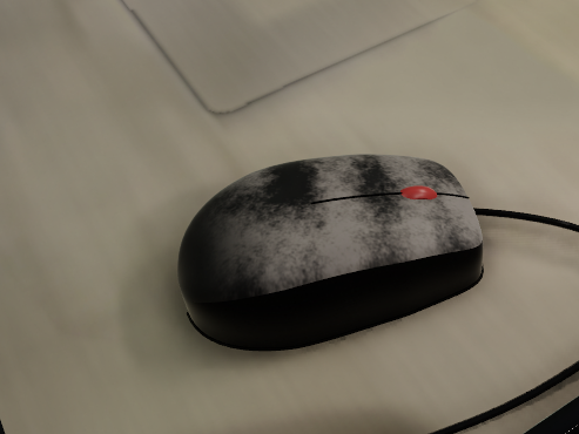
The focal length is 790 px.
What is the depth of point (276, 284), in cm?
24.6
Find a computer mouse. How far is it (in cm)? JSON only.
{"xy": [251, 282], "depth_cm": 24.7}
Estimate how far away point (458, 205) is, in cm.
27.6
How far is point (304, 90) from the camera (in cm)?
35.0
